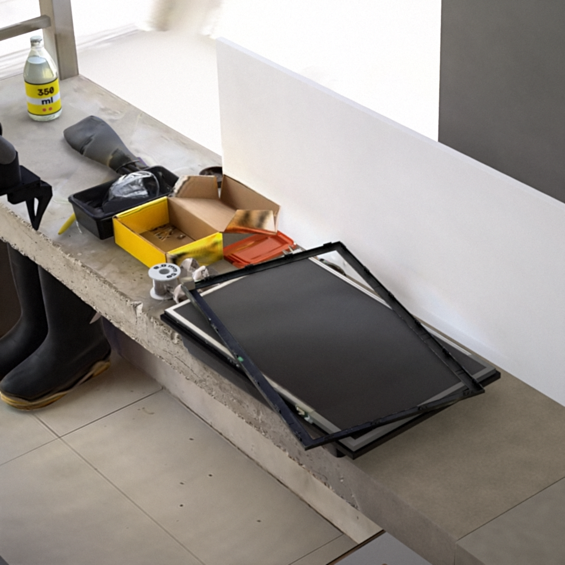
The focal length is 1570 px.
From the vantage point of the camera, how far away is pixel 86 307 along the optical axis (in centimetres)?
335.0

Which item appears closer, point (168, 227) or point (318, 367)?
point (318, 367)

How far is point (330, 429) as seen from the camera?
7.493ft

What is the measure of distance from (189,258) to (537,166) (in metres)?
0.656

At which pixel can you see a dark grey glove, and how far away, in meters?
(103,141), 3.165 meters

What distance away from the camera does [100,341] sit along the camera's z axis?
135.66 inches

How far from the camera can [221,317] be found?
8.348ft

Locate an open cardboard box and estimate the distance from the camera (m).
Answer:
[157, 227], 2.901 m

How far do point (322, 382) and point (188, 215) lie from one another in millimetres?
584

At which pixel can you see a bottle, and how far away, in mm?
(42, 99), 3274 mm

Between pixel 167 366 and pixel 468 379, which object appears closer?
pixel 468 379

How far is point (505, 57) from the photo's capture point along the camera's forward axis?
240.0 centimetres

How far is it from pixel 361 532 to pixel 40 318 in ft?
3.052

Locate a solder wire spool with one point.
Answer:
(167,276)

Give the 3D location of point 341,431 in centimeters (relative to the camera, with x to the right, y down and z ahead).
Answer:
(8.5, 21.6, 227.4)

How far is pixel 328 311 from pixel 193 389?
814 mm

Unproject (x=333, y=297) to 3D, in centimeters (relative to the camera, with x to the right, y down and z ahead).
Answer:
(8.4, 2.5, 257.6)

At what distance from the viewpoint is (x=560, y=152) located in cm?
237.7

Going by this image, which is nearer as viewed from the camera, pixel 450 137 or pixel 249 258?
pixel 450 137

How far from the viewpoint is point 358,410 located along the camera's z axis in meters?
2.318

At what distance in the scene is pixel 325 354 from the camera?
2442 mm
